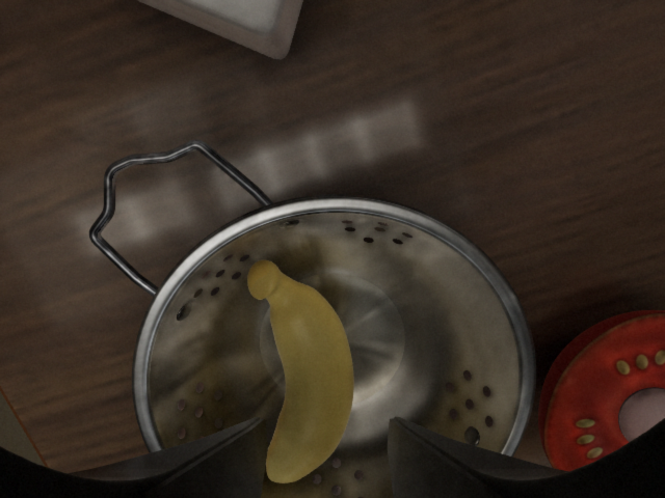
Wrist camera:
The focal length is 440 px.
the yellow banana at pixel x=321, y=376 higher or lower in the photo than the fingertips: Higher.
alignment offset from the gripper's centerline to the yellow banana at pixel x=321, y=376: 2 mm left; 11 mm up.
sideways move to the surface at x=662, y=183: 102 mm right.
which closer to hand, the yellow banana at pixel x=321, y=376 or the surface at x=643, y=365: The yellow banana at pixel x=321, y=376.
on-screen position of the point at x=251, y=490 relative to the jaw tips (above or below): Below.
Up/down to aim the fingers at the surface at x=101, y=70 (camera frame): Up.
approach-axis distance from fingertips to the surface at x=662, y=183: 47 mm.
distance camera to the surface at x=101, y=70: 124 mm.
